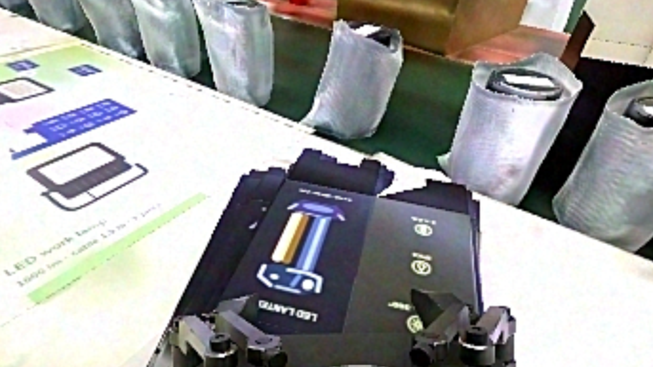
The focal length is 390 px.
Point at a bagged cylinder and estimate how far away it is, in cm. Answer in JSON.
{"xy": [233, 16], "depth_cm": 45.9}
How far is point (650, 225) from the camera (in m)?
0.33
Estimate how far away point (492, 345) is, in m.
0.11
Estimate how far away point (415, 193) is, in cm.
32.2
